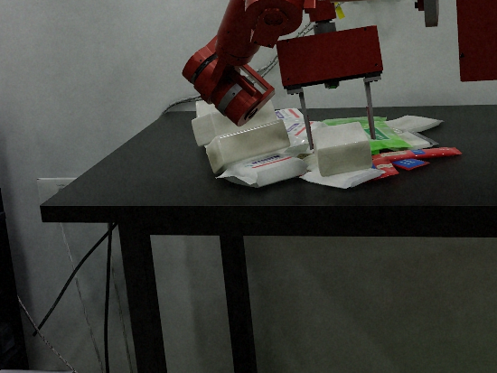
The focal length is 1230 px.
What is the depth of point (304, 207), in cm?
187.5
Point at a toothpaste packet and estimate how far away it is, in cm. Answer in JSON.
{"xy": [383, 164], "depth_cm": 199.7}
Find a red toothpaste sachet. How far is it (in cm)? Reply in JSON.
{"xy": [394, 154], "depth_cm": 204.6}
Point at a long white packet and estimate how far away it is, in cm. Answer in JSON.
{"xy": [352, 177], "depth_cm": 193.4}
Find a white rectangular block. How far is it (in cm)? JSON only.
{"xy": [229, 149], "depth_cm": 200.3}
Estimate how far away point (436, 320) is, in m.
2.53
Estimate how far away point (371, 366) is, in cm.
259.5
